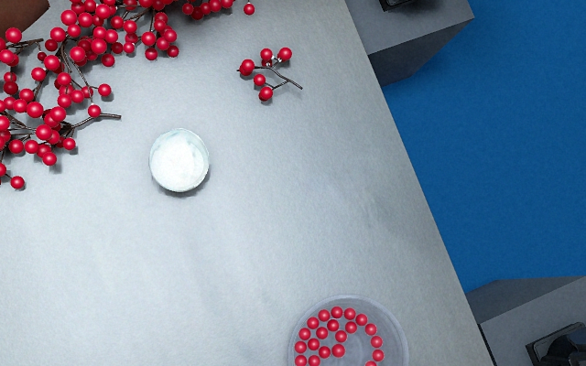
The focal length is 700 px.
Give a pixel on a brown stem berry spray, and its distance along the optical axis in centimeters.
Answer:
(246, 71), 72.5 centimeters

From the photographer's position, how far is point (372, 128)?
0.768 m

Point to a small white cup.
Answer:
(177, 167)

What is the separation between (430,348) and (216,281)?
23.7cm

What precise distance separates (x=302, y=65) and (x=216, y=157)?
14.0 cm

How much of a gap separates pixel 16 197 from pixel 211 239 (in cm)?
19.7

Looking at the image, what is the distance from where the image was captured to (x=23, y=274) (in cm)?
68.7

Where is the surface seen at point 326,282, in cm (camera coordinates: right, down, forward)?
(3.5, 10.4, 73.5)

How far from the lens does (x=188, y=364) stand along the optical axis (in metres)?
0.699

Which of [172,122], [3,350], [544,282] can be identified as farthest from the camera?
[544,282]

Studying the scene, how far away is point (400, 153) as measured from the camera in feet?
2.525

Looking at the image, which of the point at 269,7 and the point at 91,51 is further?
the point at 269,7

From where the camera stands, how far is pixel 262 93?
2.378ft

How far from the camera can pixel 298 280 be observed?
0.730m

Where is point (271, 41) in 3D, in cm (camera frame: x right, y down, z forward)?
(-2.3, -15.4, 76.4)

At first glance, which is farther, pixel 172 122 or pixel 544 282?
pixel 544 282

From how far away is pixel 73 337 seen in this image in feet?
2.250

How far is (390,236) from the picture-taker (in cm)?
75.4

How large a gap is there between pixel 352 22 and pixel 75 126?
1.051 feet
